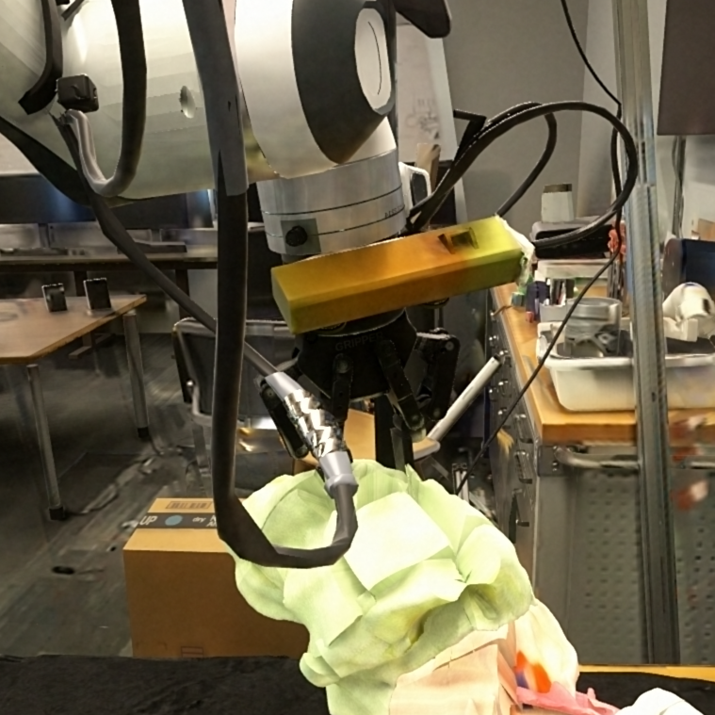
The metal rail at (665, 614) and the point at (288, 540): which of them is farther from the lens?
metal rail at (665, 614)
For this photo, is the point at (79, 187) or the point at (462, 587) closer to the camera?
point at (79, 187)
Tell me the distance from the viewpoint to the point at (193, 641). Give it in millimetres. Leave out the unit.
1333
Judging by depth only, is the point at (351, 560) nearer to the viewer than the point at (52, 679)? True or false?
true
depth from camera for the point at (194, 341)
Give it in millimetres. Leave out the unit.
2179
Please give distance of the point at (193, 641) from the point at (462, 587). Give it in millimetres. Leave out the unit.
939
Give an estimate of the distance between the point at (52, 679) and the metal rail at (665, 614). Give it in millimetres. Leave out the unit.
954
